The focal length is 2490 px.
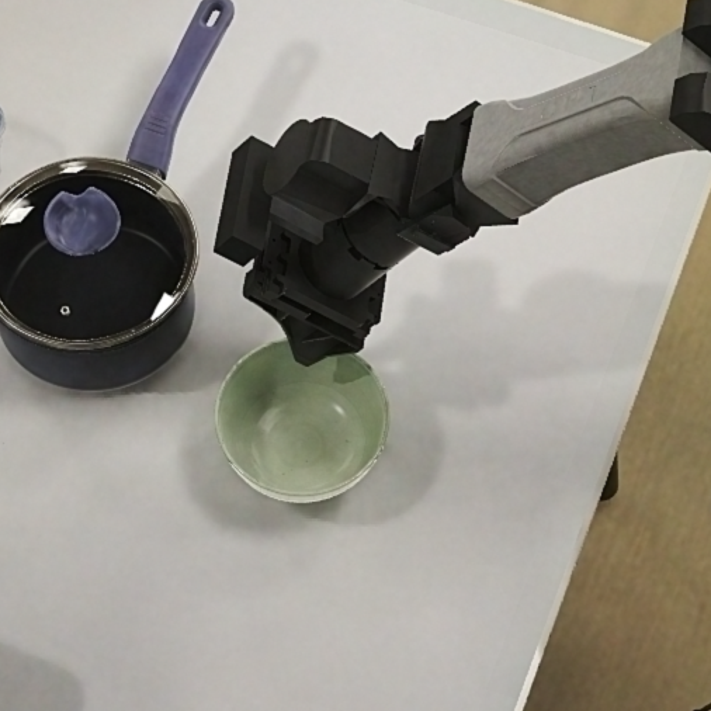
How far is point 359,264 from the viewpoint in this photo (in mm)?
1731

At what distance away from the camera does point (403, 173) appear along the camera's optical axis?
1685mm

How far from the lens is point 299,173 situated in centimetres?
166.2

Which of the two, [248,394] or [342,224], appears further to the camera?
[248,394]

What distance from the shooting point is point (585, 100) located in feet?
5.098

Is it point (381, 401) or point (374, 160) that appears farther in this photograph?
point (381, 401)

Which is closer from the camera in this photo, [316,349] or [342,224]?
[342,224]

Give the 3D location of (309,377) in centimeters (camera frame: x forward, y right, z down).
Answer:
(190.4, -3.5, 1.7)

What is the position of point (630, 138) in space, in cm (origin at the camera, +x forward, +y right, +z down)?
(154.3, 17.1, -13.5)

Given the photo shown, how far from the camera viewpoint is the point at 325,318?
5.868ft

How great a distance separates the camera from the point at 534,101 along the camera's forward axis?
5.235 feet

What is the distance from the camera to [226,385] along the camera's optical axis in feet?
6.108

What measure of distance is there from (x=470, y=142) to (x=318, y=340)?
26.3 cm

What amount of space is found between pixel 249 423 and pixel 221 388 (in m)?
0.051

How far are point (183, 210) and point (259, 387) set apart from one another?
14.7 cm

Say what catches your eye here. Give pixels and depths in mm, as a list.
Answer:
- cookware (77,219): 1847 mm
- dark blue saucepan (160,340): 1882 mm
- green bowl (290,422): 1900 mm

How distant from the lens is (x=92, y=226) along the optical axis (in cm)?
184.5

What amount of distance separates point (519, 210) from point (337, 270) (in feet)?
0.558
